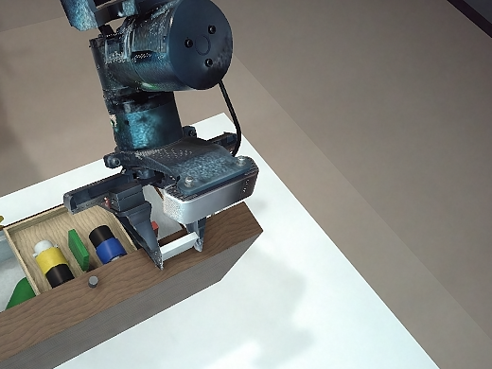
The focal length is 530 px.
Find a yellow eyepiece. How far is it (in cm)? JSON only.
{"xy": [51, 270], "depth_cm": 60.6}
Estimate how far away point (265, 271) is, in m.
0.77
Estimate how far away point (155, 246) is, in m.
0.47
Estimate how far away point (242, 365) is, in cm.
69.2
